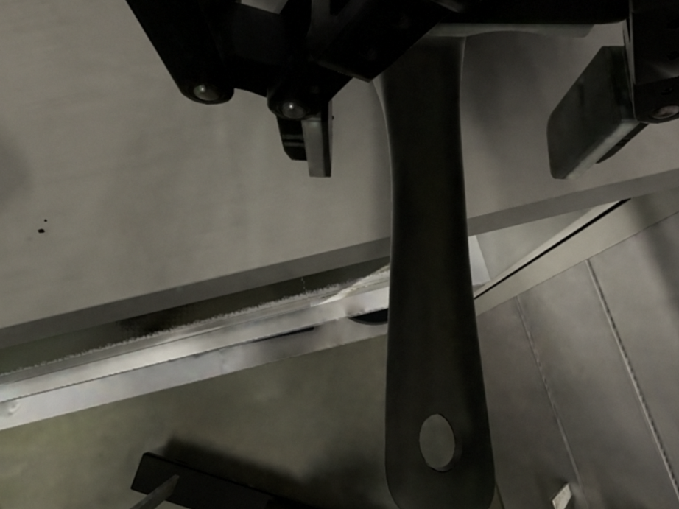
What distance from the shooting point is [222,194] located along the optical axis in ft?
0.802

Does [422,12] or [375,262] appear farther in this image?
[375,262]

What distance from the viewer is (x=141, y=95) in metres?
0.258

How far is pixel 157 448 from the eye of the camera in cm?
108.0

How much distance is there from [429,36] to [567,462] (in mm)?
610

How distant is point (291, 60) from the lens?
0.101m

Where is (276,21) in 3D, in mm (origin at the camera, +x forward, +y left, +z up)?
(110, 14, 51)

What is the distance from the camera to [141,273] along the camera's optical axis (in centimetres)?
23.4

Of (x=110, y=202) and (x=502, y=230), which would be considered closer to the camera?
(x=110, y=202)

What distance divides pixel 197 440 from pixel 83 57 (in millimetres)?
977

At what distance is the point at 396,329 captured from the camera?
14.4 centimetres

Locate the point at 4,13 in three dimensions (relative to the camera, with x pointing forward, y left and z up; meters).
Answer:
(0.270, 0.179, 0.129)

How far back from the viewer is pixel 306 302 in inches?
23.87

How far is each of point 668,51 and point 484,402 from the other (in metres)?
0.092

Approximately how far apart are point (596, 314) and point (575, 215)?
0.119 m

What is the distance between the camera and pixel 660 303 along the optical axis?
0.397 metres

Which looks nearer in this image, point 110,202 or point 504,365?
point 110,202
